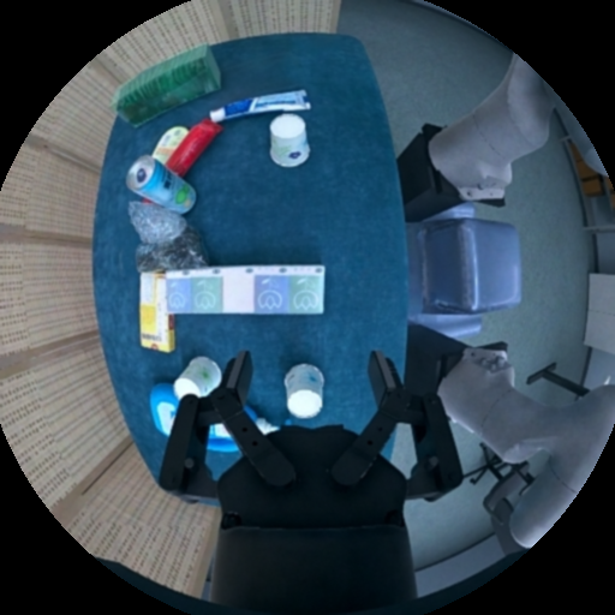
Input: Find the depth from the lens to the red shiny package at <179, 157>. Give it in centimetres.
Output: 30.7 cm.
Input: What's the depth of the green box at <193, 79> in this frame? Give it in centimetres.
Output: 26.0 cm.
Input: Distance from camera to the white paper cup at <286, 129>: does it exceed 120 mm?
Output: Yes.
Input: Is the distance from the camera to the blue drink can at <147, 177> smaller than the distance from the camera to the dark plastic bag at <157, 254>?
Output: Yes.
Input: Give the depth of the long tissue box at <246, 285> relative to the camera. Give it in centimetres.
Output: 33.7 cm.
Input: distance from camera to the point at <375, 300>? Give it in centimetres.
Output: 39.2 cm.
